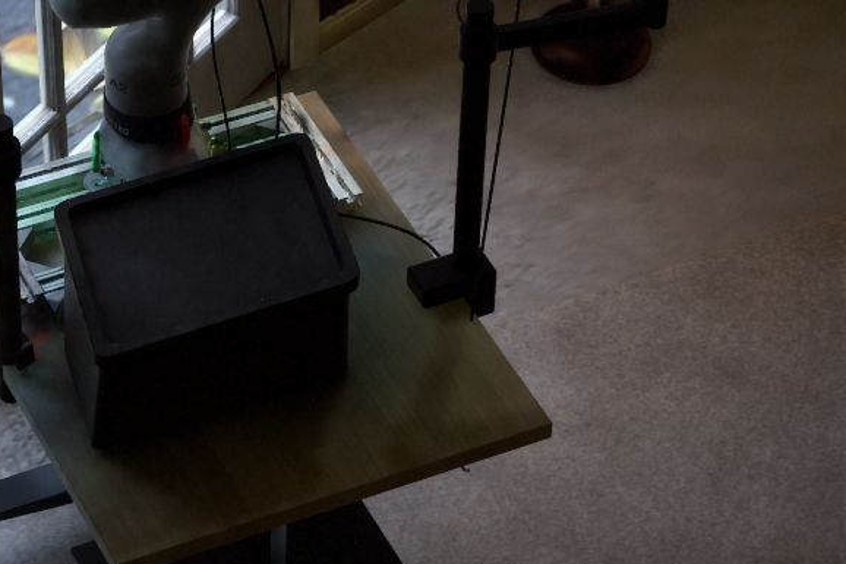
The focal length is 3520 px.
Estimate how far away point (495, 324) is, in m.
5.71
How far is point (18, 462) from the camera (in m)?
5.47
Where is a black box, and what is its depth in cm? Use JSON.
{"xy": [267, 248], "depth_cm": 450.9}
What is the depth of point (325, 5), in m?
6.13
